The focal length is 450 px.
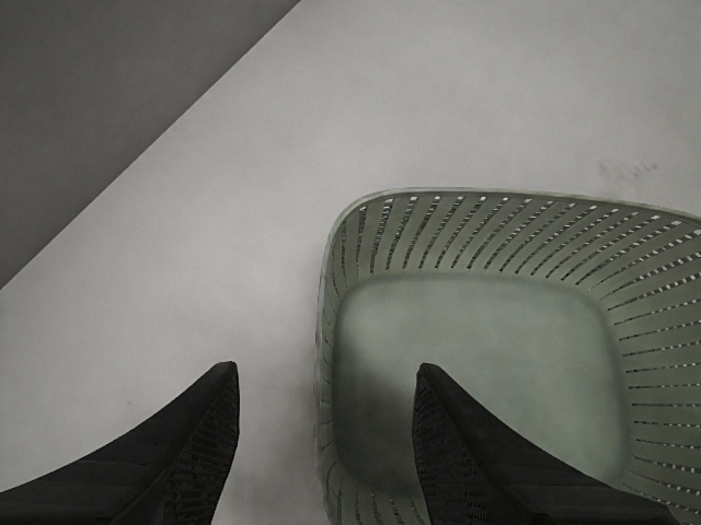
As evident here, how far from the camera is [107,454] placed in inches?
2.96

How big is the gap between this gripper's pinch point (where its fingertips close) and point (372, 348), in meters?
0.144

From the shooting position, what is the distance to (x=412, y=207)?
0.706ft

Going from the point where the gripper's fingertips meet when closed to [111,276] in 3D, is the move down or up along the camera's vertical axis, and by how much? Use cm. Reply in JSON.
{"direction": "up", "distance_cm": 2.8}

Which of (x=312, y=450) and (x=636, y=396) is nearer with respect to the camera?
(x=312, y=450)

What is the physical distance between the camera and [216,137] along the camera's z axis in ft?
0.990

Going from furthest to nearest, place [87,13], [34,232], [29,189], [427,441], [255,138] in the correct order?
[255,138], [34,232], [29,189], [87,13], [427,441]

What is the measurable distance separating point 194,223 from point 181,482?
0.718ft

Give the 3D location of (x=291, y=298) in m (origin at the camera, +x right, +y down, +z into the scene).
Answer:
(-0.036, 0.022, 0.273)

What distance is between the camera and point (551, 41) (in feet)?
1.239

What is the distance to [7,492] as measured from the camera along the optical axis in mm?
61

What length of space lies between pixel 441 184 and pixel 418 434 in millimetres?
228

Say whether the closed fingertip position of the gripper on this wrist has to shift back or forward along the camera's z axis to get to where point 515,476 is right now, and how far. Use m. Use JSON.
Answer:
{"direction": "back", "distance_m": 0.055}

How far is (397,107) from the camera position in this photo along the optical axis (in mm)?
332

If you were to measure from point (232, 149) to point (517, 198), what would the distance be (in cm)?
18.6

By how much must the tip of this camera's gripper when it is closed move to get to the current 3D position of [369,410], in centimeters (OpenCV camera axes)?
(1.7, 4.8, 13.0)

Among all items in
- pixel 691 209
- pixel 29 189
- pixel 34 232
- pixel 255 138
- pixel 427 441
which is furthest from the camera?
pixel 691 209

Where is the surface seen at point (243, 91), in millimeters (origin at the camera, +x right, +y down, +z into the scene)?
(-75, -121, 317)

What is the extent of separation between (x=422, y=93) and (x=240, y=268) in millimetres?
190

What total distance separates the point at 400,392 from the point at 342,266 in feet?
0.267

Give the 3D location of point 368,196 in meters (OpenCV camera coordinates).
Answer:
(0.008, -0.029, 0.195)

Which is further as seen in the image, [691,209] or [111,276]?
[691,209]

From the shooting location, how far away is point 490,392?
0.268m

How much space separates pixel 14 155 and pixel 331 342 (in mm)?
179

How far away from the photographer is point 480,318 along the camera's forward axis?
0.283 metres

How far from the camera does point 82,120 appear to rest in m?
0.233

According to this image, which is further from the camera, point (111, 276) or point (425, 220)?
point (111, 276)
